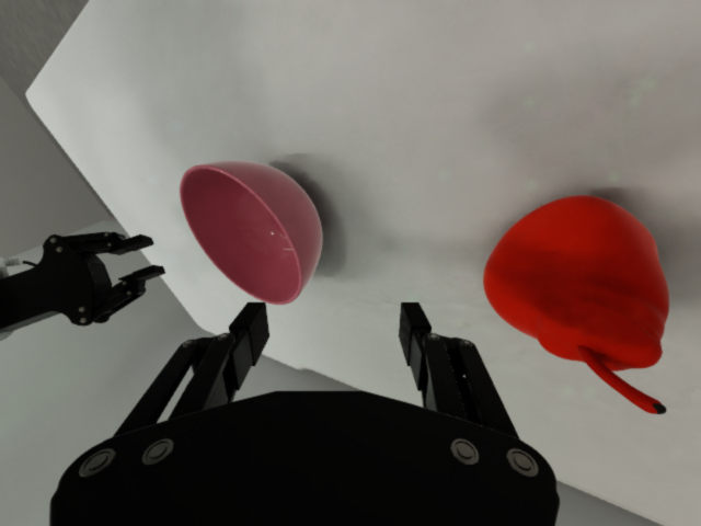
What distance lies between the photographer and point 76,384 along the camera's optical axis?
2.297 ft

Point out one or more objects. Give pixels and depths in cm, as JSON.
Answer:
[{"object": "pink bowl", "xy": [245, 235], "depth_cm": 30.7}, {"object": "red fruit", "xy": [563, 301], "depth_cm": 11.9}]

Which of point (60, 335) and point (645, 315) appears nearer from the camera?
point (645, 315)

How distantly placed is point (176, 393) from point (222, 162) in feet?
2.024

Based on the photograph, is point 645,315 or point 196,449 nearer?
point 196,449

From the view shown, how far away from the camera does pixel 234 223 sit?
298 mm

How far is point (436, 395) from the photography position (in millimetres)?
67

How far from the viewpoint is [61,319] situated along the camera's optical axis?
1052 mm

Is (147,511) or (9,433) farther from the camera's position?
(9,433)

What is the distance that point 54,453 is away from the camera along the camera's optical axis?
1.759 ft

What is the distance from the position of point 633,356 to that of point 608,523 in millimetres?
361

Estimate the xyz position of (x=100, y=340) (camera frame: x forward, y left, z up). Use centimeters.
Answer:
(85.4, 82.6, -25.5)

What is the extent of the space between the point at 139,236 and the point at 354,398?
289 millimetres

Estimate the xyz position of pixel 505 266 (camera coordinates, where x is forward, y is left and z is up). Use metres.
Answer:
(0.146, -0.087, -0.002)

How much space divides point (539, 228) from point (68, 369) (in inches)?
45.95

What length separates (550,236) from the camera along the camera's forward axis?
5.11 inches

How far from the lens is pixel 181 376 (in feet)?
0.246

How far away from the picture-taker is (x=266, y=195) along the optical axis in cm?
19.0
